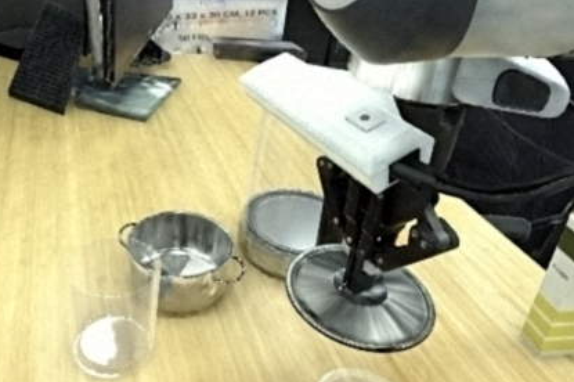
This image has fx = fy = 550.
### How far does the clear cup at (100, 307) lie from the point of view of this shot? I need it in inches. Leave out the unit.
18.5

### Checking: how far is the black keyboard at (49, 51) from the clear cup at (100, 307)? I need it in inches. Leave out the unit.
30.9

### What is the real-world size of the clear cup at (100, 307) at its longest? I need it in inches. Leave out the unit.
5.1

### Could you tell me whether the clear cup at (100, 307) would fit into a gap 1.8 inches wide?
No.

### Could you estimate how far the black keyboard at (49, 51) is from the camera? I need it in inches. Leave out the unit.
45.1

